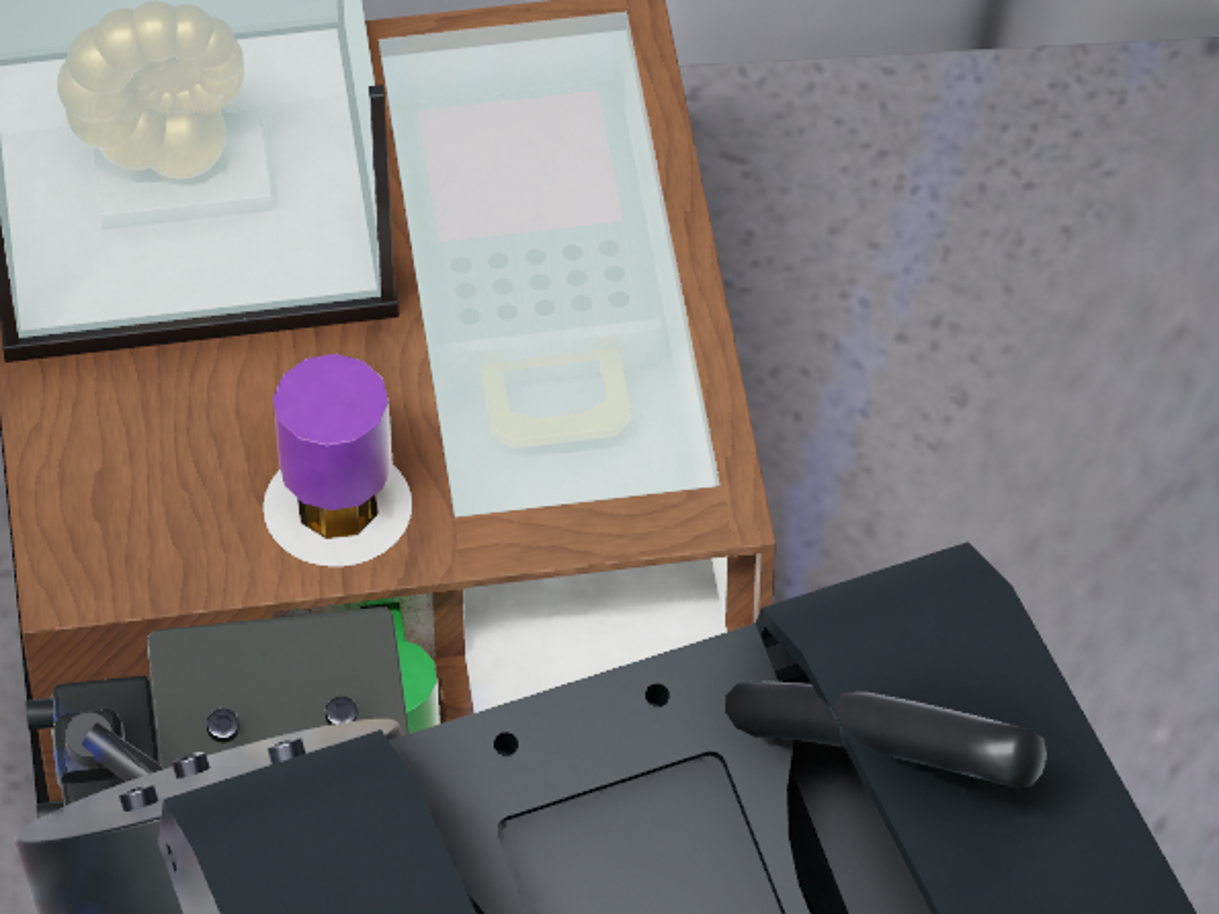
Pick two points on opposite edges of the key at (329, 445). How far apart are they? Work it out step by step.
Actual size ≈ 2.3 cm
Opposite edges: (276, 450), (390, 440)
Size in pixels = √((390 − 276)² + (450 − 440)²) = 114 px
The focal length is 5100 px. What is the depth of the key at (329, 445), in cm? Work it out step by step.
Depth = focal length × actual size / size in pixels = 5100 × 2.3 / 114 = 102.9 cm
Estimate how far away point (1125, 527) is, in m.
1.125
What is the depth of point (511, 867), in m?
0.497
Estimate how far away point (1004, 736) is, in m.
0.472
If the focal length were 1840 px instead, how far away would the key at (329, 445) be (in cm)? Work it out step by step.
Depth = focal length × actual size / size in pixels = 1840 × 2.3 / 114 = 37.1 cm
